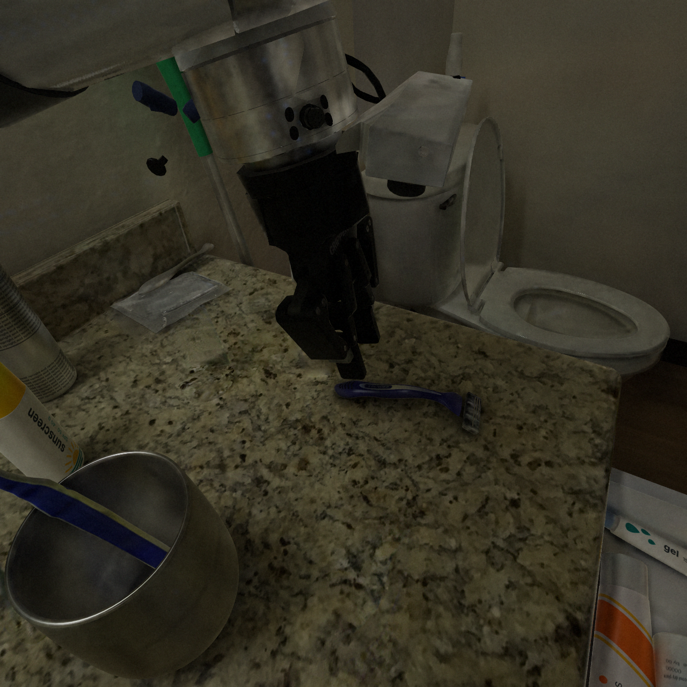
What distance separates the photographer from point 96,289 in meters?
0.49

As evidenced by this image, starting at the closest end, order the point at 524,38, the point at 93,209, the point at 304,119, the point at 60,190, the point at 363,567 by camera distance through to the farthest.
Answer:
the point at 304,119 → the point at 363,567 → the point at 60,190 → the point at 93,209 → the point at 524,38

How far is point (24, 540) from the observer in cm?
18.7

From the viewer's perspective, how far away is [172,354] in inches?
17.19

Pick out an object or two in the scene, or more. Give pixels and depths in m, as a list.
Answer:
- toilet seat [508, 286]: 1.173 m
- blue razor [366, 390]: 0.361 m
- toilet lid [477, 220]: 1.038 m
- slender utensil [148, 287]: 0.512 m
- silver flat packet [194, 289]: 0.518 m

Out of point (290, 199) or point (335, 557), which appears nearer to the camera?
point (290, 199)

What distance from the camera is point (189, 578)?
0.19 meters

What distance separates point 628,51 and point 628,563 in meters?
1.27

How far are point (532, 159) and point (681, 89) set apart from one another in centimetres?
37.5

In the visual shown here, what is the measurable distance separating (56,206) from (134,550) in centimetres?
39.4

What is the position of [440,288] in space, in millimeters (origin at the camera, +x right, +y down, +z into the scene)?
(261, -148, 1093)

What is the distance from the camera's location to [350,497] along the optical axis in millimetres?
302

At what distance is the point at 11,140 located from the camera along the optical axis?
1.291ft

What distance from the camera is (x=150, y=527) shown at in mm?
264

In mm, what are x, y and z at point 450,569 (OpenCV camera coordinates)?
(68, 145, 261)

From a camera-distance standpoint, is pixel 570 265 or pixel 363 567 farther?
pixel 570 265

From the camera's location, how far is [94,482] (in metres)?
0.22

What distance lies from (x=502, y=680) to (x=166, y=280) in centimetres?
51.6
